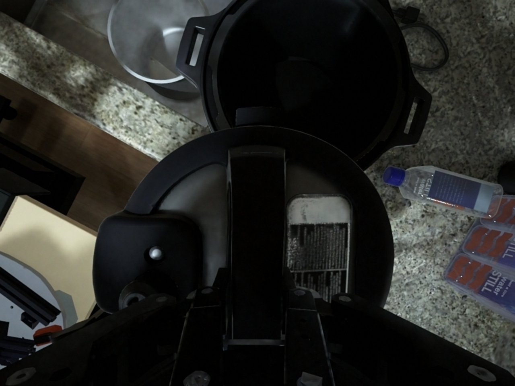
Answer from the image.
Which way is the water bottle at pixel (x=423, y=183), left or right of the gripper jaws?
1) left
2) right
2)
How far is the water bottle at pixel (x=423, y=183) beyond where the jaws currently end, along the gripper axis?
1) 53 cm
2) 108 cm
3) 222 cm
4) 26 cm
4)
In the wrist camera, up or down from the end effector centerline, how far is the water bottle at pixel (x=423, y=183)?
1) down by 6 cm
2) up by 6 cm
2)
